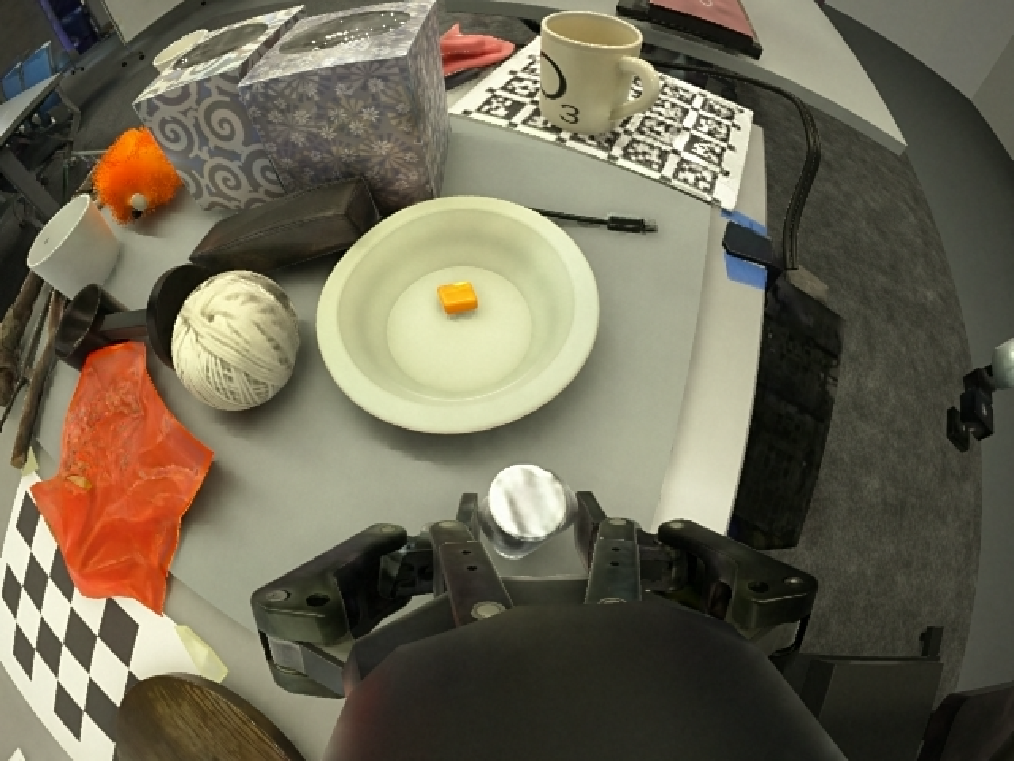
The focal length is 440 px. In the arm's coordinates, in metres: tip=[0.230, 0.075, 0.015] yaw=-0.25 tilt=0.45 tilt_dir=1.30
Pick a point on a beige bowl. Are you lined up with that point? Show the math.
Beige bowl: at (400, 346)
Going straight down, the gripper lands at: (523, 522)
Offset right in the picture ≈ -0.074 m
Offset up in the picture ≈ 0.102 m
Picture right, in the arm's axes = (cos(yaw), sin(yaw)) = (cos(-0.25), sin(-0.25)) = (0.969, -0.247)
Picture up, in the arm's axes = (-sin(yaw), cos(yaw)) = (0.247, 0.969)
Move = offset right · picture right + offset up · picture up = -0.074 · (0.969, -0.247) + 0.102 · (0.247, 0.969) = (-0.047, 0.117) m
Target = tip + move = (0.230, 0.075) + (-0.047, 0.117) = (0.183, 0.192) m
Length of the move = √((-0.047)² + 0.117²) = 0.126 m
Lined up (within 0.02 m)? 0.126 ≥ 0.02, so no
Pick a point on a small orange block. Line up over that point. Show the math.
Small orange block: at (453, 300)
Going straight down, the gripper lands at: (523, 522)
Offset right in the picture ≈ -0.041 m
Offset up in the picture ≈ 0.127 m
Picture right, in the arm's axes = (cos(yaw), sin(yaw)) = (cos(-0.25), sin(-0.25)) = (0.969, -0.247)
Picture up, in the arm's axes = (-sin(yaw), cos(yaw)) = (0.247, 0.969)
Move = offset right · picture right + offset up · picture up = -0.041 · (0.969, -0.247) + 0.127 · (0.247, 0.969) = (-0.008, 0.133) m
Target = tip + move = (0.230, 0.075) + (-0.008, 0.133) = (0.222, 0.208) m
Length of the move = √((-0.008)² + 0.133²) = 0.133 m
Lined up already (within 0.02 m)? 0.133 ≥ 0.02, so no
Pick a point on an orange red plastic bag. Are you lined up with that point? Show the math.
Orange red plastic bag: at (89, 516)
Going straight down, the gripper lands at: (523, 522)
Offset right in the picture ≈ -0.307 m
Offset up in the picture ≈ -0.028 m
Picture right, in the arm's axes = (cos(yaw), sin(yaw)) = (cos(-0.25), sin(-0.25)) = (0.969, -0.247)
Picture up, in the arm's axes = (-sin(yaw), cos(yaw)) = (0.247, 0.969)
Move = offset right · picture right + offset up · picture up = -0.307 · (0.969, -0.247) + (-0.028) · (0.247, 0.969) = (-0.304, 0.049) m
Target = tip + move = (0.230, 0.075) + (-0.304, 0.049) = (-0.074, 0.124) m
Length of the move = √((-0.304)² + 0.049²) = 0.308 m
Lined up (within 0.02 m)? 0.308 ≥ 0.02, so no
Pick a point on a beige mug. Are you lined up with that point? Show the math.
Beige mug: at (569, 97)
Going straight down, the gripper lands at: (523, 522)
Offset right in the picture ≈ 0.044 m
Offset up in the picture ≈ 0.324 m
Picture right, in the arm's axes = (cos(yaw), sin(yaw)) = (cos(-0.25), sin(-0.25)) = (0.969, -0.247)
Picture up, in the arm's axes = (-sin(yaw), cos(yaw)) = (0.247, 0.969)
Move = offset right · picture right + offset up · picture up = 0.044 · (0.969, -0.247) + 0.324 · (0.247, 0.969) = (0.123, 0.303) m
Target = tip + move = (0.230, 0.075) + (0.123, 0.303) = (0.353, 0.378) m
Length of the move = √(0.123² + 0.303²) = 0.327 m
Lined up (within 0.02 m)? 0.327 ≥ 0.02, so no
